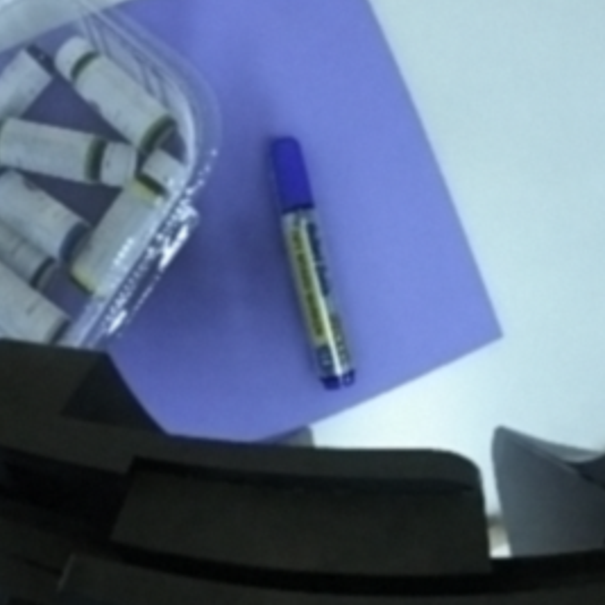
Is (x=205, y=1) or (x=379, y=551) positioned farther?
(x=205, y=1)

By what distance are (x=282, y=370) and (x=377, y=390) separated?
0.05m

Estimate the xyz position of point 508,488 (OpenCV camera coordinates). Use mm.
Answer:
(53, 52, 130)

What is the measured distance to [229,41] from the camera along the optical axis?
0.27m

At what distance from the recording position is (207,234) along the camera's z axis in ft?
0.90

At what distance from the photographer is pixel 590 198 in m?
0.29

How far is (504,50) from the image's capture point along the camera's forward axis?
0.920ft

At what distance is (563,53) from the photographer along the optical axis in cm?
28.3

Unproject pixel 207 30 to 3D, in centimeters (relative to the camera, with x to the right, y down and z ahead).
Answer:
(-5.8, -14.8, 26.7)

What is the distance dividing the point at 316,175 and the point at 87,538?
248 mm

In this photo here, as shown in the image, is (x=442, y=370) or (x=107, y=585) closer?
(x=107, y=585)

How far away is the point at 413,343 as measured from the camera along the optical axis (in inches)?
11.13

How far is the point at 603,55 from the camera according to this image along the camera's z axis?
0.936 feet

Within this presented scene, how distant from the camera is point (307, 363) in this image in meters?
0.28

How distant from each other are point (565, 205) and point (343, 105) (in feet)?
0.48

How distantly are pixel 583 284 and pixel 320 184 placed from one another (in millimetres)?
170
